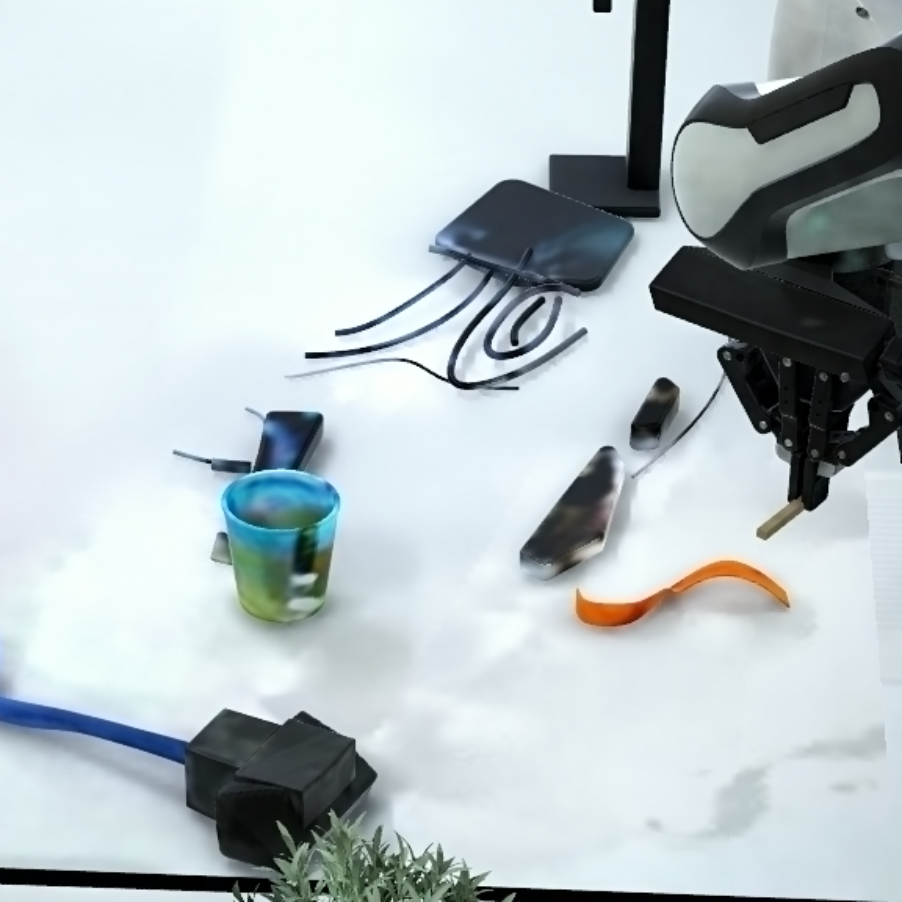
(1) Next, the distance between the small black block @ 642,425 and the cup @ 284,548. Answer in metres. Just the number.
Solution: 0.32
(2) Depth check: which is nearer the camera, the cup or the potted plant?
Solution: potted plant
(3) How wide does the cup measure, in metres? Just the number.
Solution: 0.07
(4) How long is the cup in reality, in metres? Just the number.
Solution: 0.10
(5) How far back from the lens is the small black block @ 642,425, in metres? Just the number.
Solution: 2.22
